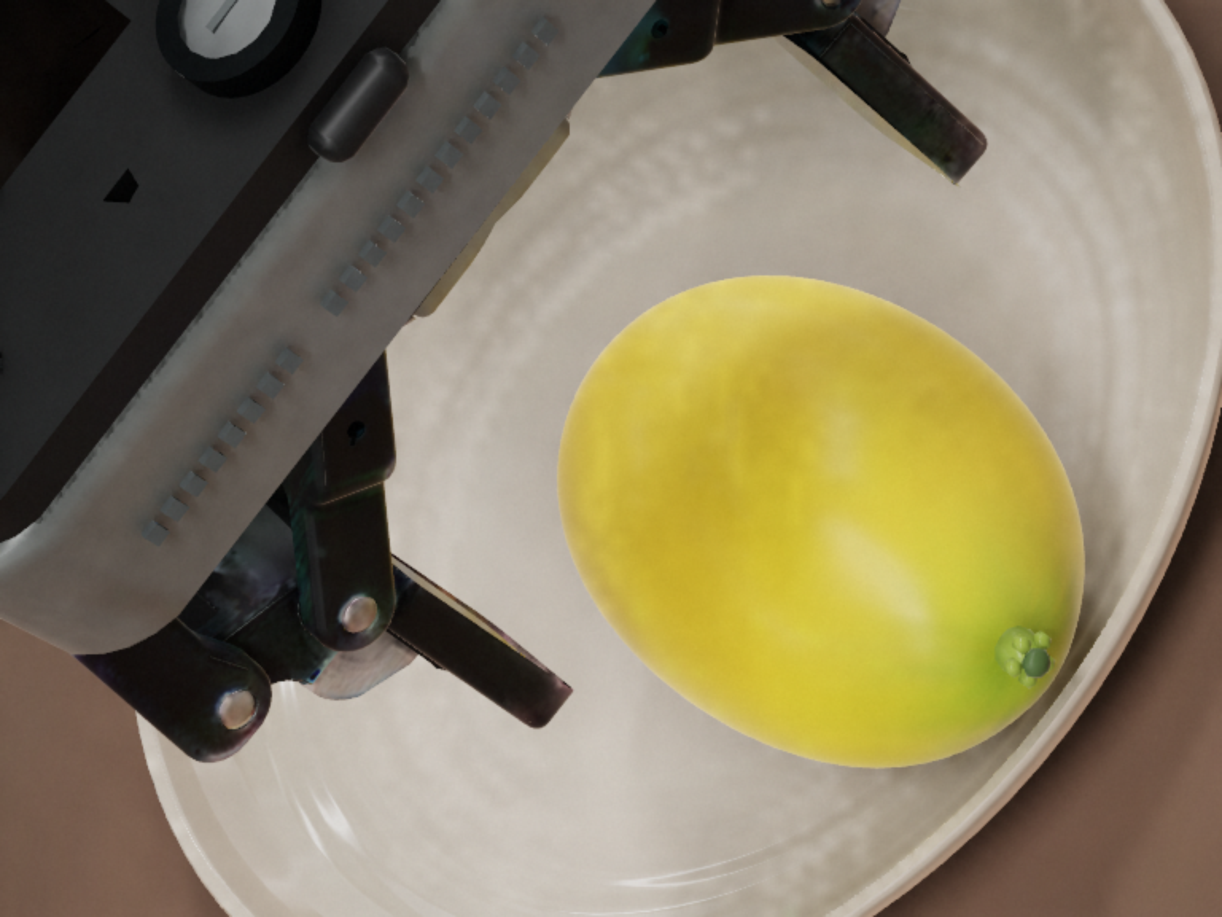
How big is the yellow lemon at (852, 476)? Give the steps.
Real size ~ 6.2 cm
Edge pixels: (699, 708), (948, 334)
Apparent size = sqrt((948 - 699)**2 + (708 - 334)**2) = 449 px
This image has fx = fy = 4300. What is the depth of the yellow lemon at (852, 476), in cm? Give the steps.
Depth = focal length * real size / apparent size = 4300 * 6.2 / 449 = 59.4 cm
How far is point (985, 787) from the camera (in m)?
0.587
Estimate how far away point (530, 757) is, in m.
0.669
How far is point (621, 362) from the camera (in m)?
0.609
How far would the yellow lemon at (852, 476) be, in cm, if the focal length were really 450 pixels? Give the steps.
Depth = focal length * real size / apparent size = 450 * 6.2 / 449 = 6.2 cm
